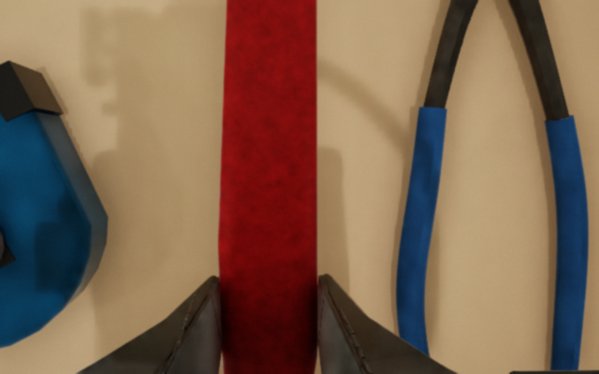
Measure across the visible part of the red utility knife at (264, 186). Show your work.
Real size ≈ 2.4 cm
Opposite edges: (219, 187), (317, 186)
Size in pixels = √((317 − 219)² + (187 − 186)²) = 98 px
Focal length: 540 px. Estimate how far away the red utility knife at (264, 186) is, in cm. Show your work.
Depth = focal length × real size / size in pixels = 540 × 2.4 / 98 = 13.2 cm
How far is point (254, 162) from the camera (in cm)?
13.1
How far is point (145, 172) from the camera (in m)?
0.168
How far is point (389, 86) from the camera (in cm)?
17.5
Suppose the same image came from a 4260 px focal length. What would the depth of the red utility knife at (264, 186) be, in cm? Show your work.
Depth = focal length × real size / size in pixels = 4260 × 2.4 / 98 = 104.3 cm
